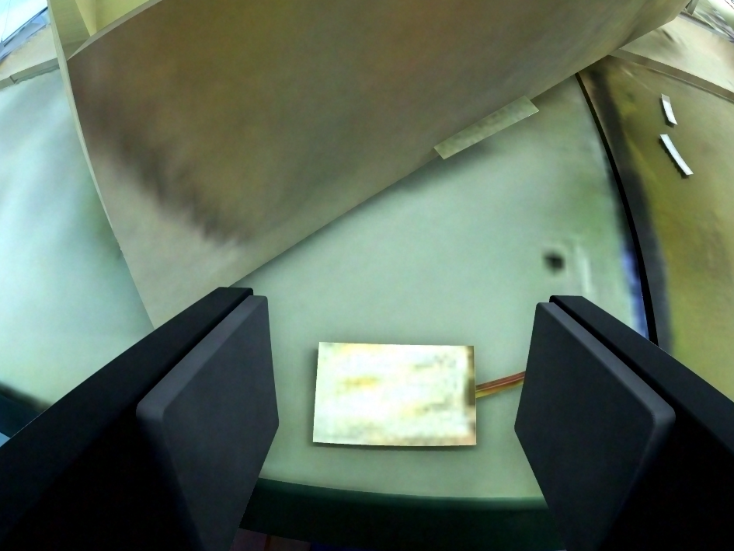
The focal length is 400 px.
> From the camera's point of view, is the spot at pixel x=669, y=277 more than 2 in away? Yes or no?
Yes.
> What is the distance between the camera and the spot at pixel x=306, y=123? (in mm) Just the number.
62
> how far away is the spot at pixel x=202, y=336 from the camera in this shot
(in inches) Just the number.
1.8
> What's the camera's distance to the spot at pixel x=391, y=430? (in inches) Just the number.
3.2
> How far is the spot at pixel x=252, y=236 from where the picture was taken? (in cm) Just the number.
8.4
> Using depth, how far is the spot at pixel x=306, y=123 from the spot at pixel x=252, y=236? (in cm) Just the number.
3.2
